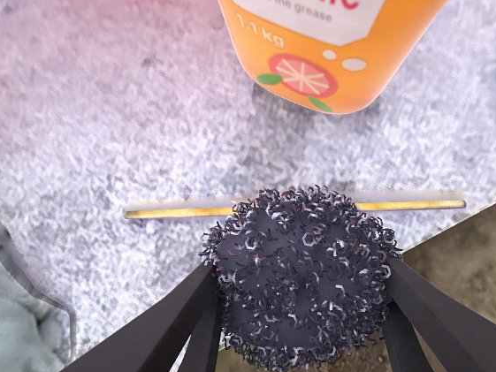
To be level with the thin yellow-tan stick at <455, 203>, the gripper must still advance 85 millimetres.
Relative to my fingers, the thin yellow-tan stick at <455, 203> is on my right.
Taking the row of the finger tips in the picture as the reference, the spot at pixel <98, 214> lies above it.
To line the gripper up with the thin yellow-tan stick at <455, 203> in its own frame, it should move 109 millimetres to the right and 31 millimetres down.
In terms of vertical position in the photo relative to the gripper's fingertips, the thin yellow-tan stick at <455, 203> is further up.
